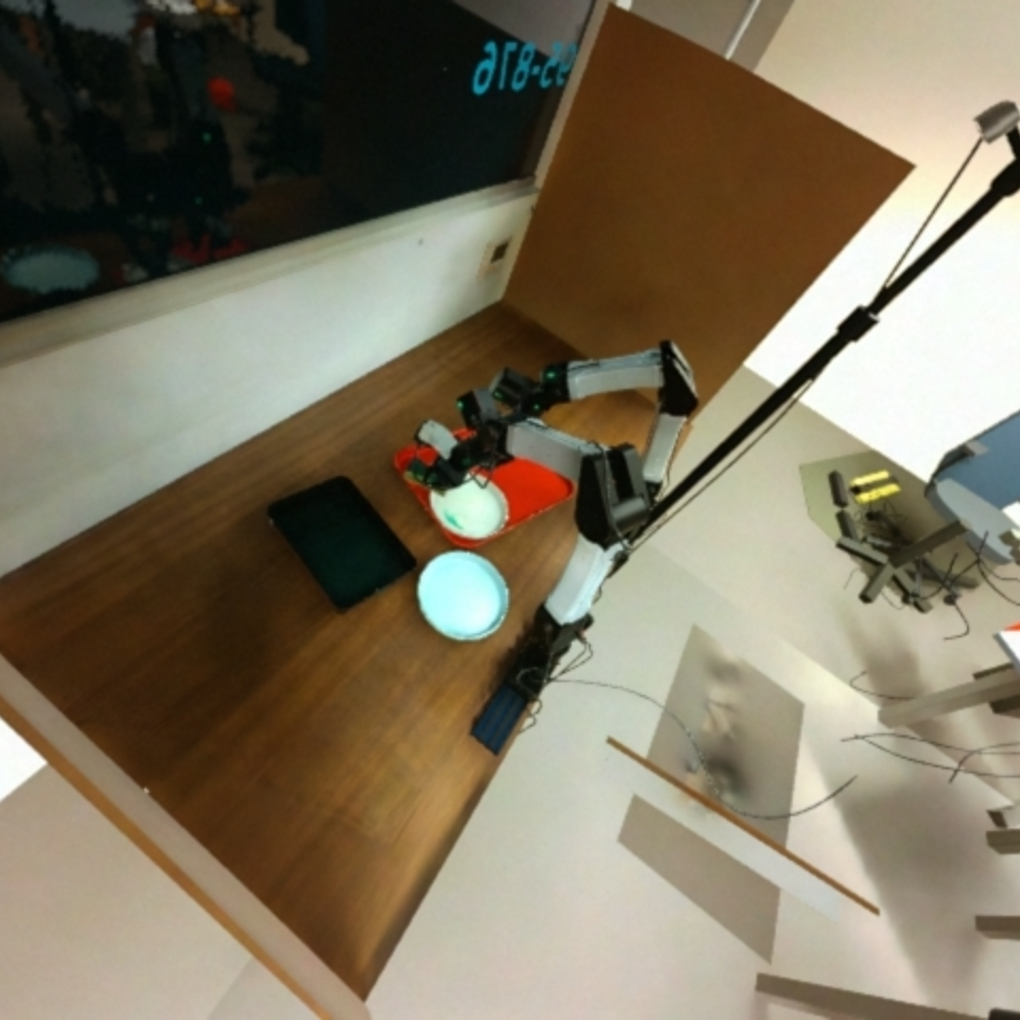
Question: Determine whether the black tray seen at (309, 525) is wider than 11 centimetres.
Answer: yes

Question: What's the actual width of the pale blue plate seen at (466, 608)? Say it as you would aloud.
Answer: eighteen centimetres

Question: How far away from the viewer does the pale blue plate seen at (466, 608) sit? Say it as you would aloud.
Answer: one hundred one centimetres

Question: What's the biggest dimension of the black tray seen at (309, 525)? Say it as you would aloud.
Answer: twenty-six centimetres

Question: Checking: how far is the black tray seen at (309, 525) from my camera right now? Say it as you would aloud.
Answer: one hundred centimetres

